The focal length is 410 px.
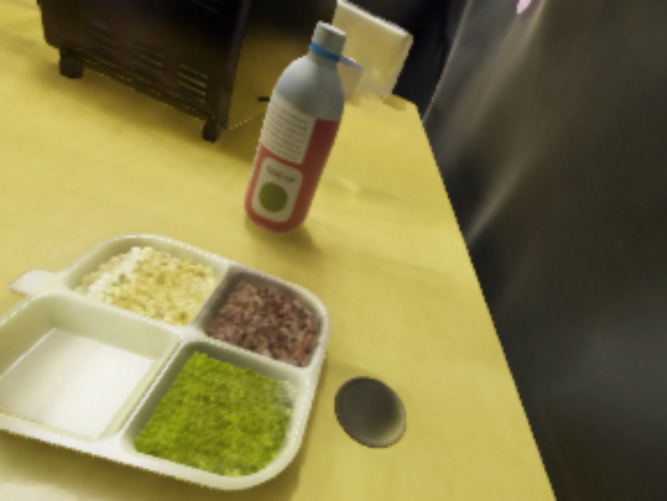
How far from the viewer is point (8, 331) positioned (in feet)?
0.805

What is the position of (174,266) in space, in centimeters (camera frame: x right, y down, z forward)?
(-12.2, 1.3, 33.0)

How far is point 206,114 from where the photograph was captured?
20.72 inches

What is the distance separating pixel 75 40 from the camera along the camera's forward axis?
51.6 cm

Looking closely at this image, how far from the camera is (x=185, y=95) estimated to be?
51.5cm

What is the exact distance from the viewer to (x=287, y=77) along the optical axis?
1.156 feet

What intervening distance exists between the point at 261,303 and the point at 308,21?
497mm

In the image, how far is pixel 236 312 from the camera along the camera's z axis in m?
0.312

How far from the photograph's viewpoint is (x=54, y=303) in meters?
0.269

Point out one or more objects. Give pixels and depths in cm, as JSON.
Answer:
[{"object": "white divided tray", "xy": [176, 333], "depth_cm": 27.2}]

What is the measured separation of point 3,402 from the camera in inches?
9.06

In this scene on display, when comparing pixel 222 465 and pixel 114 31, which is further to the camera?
pixel 114 31

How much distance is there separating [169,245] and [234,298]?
0.224ft

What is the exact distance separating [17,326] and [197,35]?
14.01 inches

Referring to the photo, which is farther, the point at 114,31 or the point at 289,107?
the point at 114,31

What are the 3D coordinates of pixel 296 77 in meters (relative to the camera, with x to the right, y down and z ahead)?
(-0.031, -0.144, 0.347)

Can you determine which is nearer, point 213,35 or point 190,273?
point 190,273

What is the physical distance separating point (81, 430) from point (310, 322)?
150 millimetres
